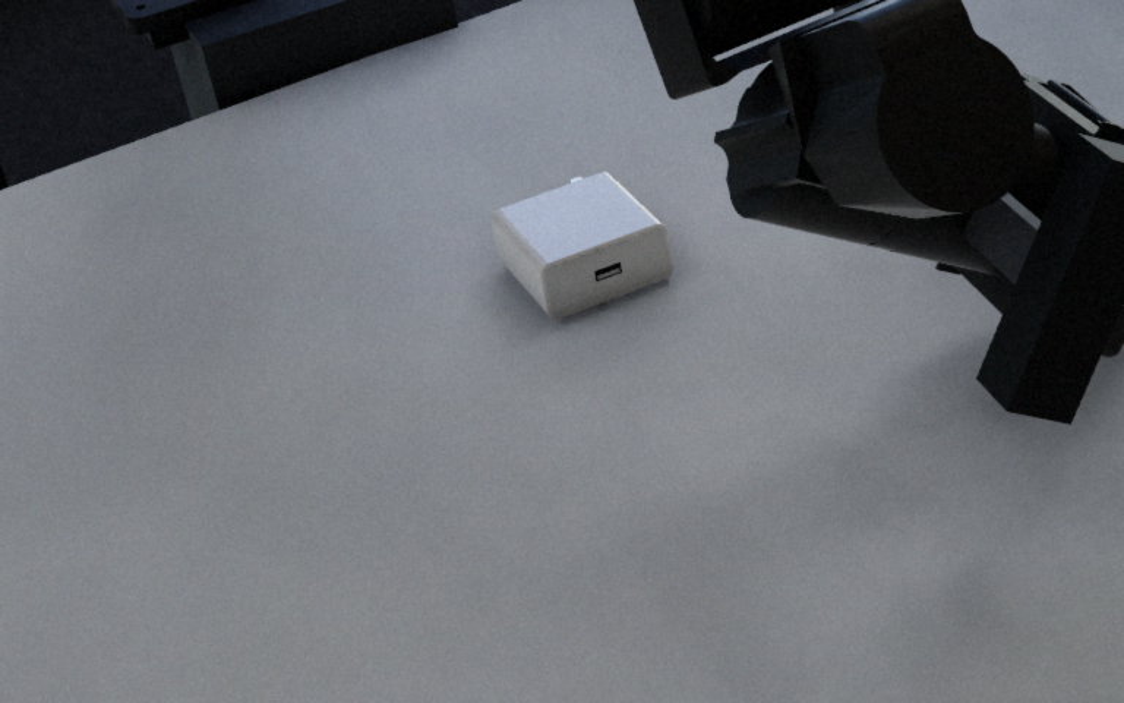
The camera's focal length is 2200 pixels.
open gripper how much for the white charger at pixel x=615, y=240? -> roughly 6.9 cm
